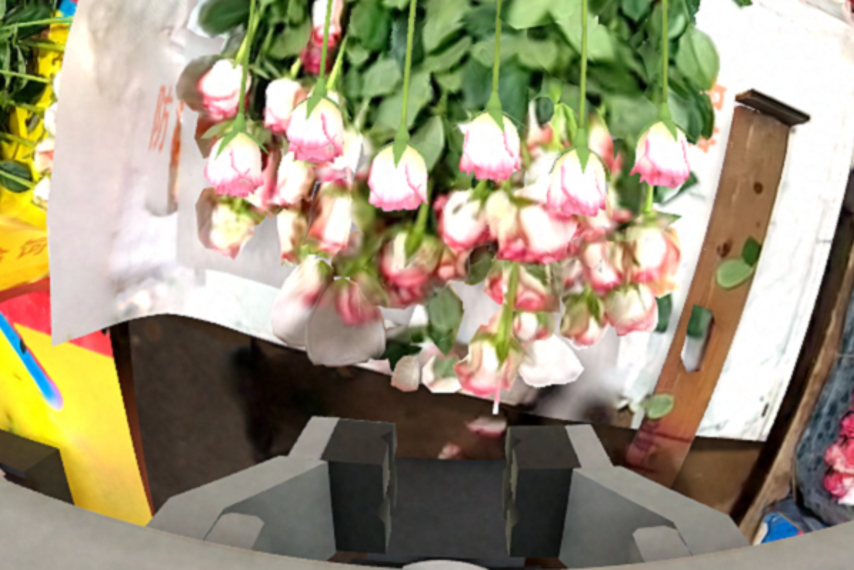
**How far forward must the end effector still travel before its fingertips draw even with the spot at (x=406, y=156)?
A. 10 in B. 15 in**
A

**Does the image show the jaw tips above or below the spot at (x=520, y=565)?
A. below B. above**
B

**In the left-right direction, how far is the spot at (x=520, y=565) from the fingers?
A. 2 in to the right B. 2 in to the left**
A

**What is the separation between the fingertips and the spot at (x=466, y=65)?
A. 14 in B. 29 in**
A

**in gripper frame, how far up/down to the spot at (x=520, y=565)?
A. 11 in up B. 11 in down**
B

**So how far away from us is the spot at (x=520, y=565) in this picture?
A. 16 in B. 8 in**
A

